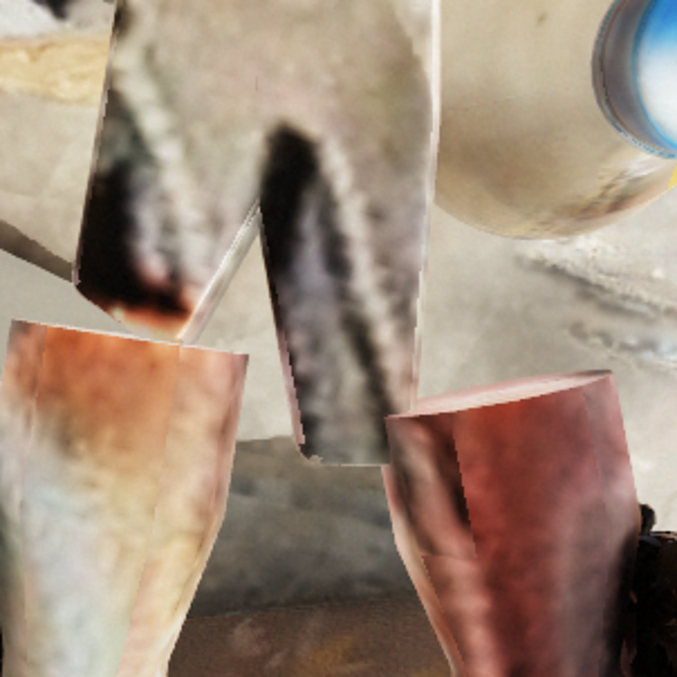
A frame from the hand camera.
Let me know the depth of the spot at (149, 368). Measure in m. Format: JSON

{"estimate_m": 0.072}

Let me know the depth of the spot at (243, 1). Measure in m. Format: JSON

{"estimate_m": 0.079}

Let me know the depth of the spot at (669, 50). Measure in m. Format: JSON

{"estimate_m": 0.140}

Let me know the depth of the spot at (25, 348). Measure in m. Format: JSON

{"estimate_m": 0.074}

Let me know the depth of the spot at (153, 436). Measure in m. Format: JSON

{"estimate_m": 0.072}

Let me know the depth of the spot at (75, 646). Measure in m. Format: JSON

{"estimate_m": 0.073}

